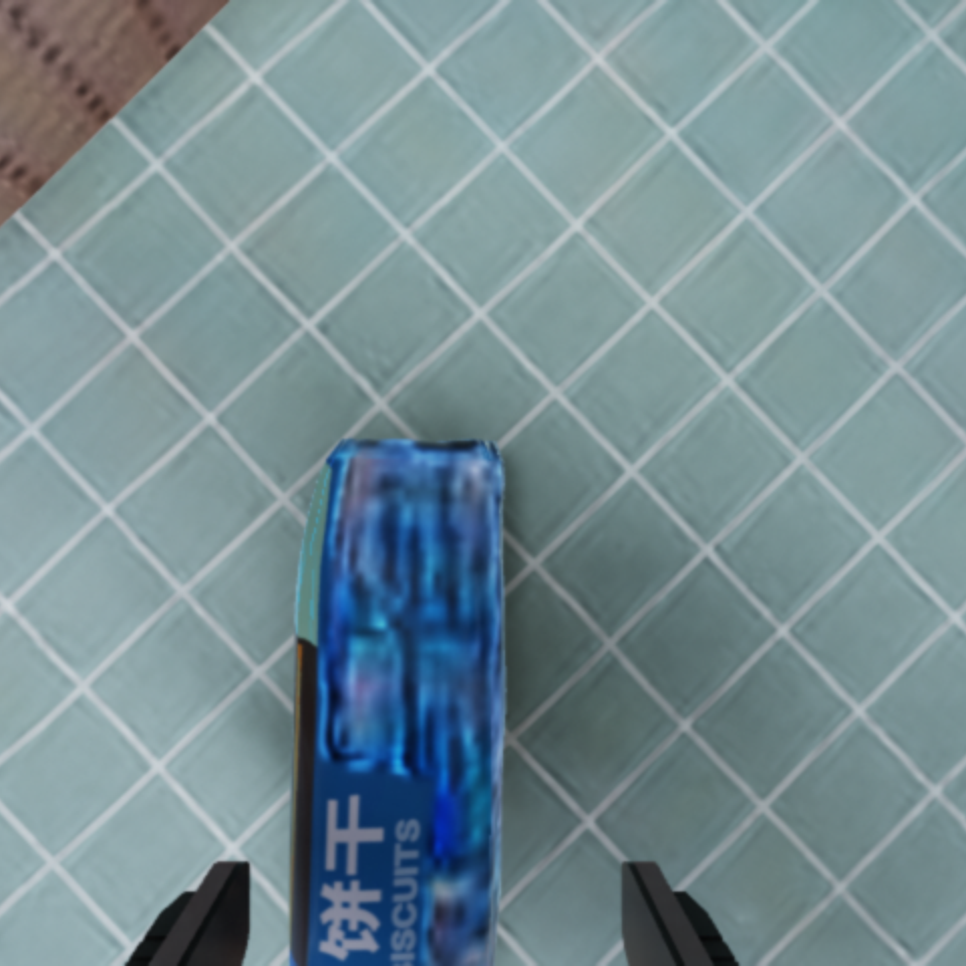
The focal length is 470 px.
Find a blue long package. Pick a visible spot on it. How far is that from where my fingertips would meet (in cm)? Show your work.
Where the fingertips would meet: pixel (436, 877), depth ~ 11.4 cm
Blue long package: pixel (421, 878), depth ~ 12.0 cm
Forward = object depth - fingertip depth = 12.0 - 11.4 = 0.6 cm
Right of the fingertips ~ -0.4 cm
Down from the fingertips ~ 0.5 cm
Total distance = sqrt(forward**2 + right**2 + down**2) = sqrt(0.6**2 + (-0.4)**2 + 0.5**2) = 0.9 cm
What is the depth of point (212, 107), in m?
0.167
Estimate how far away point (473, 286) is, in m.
0.166
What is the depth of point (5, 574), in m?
0.162
